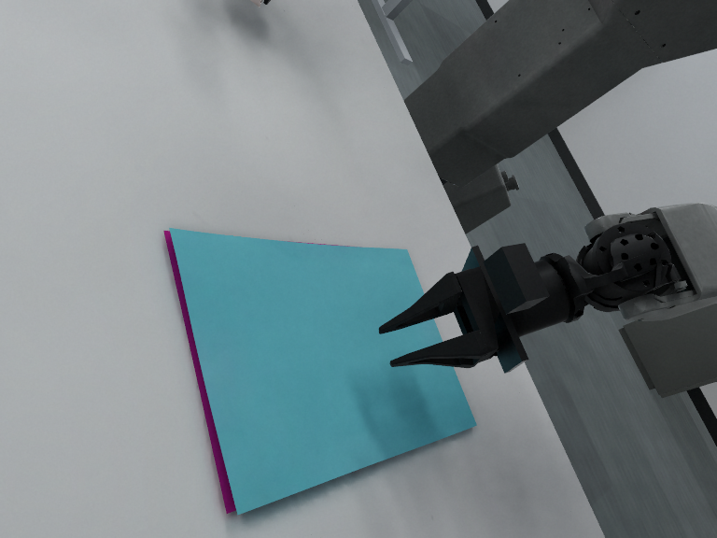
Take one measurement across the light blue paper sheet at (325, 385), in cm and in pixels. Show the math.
Physical size ≈ 21.3 cm
Edge pixels: (271, 240), (357, 469)
Size in the image = √((357 − 271)² + (469 − 240)²) = 245 px
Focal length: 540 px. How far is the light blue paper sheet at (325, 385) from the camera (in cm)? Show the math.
Depth = focal length × physical size / size in the image = 540 × 21.3 / 245 = 46.9 cm
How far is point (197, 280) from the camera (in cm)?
41.2
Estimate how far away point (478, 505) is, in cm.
52.6
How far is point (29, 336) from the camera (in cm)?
32.4
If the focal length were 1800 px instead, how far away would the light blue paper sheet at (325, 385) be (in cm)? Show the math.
Depth = focal length × physical size / size in the image = 1800 × 21.3 / 245 = 156.5 cm
